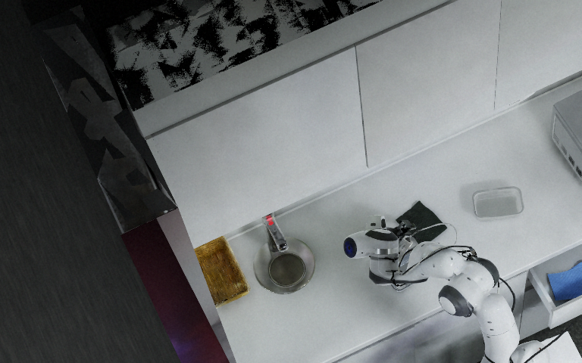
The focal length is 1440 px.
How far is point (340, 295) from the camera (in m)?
5.024
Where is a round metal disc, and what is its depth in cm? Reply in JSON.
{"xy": [289, 269], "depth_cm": 507.5}
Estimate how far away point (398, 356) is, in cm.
519.4
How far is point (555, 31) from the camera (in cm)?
431.3
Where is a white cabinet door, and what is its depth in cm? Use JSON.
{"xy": [433, 85], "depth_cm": 425.6}
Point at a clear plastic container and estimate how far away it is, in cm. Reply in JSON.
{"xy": [486, 206], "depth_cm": 512.2}
